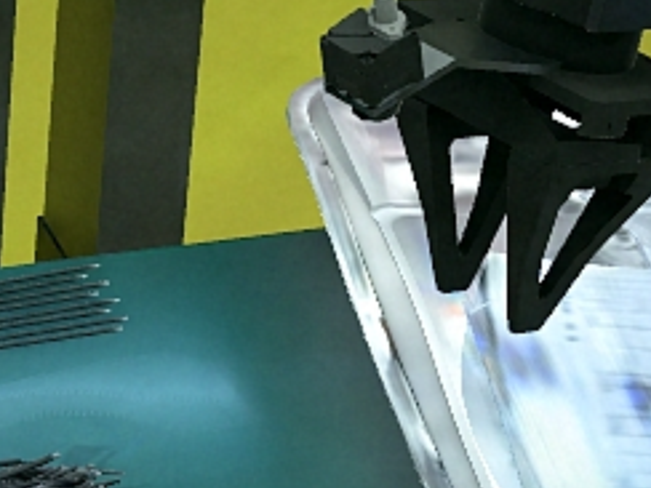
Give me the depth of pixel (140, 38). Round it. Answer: 2.1 metres.
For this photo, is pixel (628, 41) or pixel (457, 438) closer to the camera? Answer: Pixel (628, 41).
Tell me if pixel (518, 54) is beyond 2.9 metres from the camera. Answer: Nope.
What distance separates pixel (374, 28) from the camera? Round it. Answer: 1.5 metres.
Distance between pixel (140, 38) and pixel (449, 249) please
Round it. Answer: 0.5 metres.
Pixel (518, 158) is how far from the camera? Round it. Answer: 1.5 metres.
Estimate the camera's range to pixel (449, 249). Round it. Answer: 1.6 metres.
